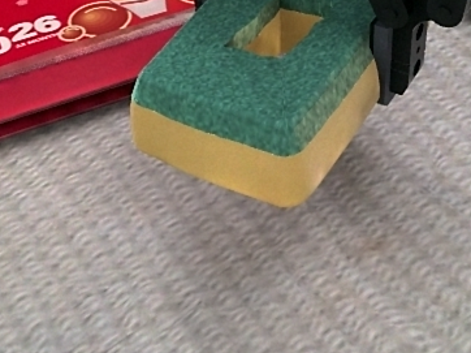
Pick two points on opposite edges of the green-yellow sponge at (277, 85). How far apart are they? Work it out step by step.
Actual size ≈ 7.4 cm
Opposite edges: (197, 10), (344, 148)
Size in pixels = sqrt((344 - 197)^2 + (148 - 10)^2) = 202 px
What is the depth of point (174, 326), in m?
0.335
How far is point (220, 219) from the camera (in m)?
0.371
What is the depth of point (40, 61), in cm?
43.0
